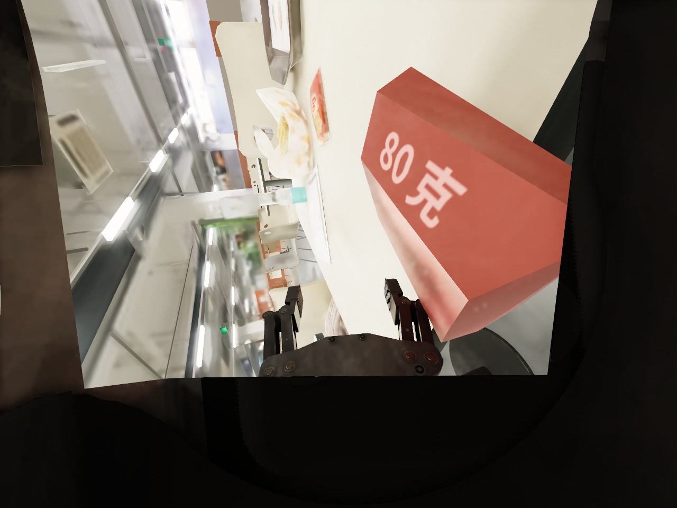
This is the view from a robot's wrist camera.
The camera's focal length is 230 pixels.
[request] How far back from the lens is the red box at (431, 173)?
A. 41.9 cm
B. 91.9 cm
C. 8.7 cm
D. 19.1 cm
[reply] C
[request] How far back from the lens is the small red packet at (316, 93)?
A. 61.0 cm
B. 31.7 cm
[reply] B
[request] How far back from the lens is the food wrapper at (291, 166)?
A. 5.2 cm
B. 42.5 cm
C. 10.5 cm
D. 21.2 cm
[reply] B
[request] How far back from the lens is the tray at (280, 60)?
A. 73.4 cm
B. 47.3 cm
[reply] B
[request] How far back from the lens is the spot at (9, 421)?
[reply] 1.0 cm.
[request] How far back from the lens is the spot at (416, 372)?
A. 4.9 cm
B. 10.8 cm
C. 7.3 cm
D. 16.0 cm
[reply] B
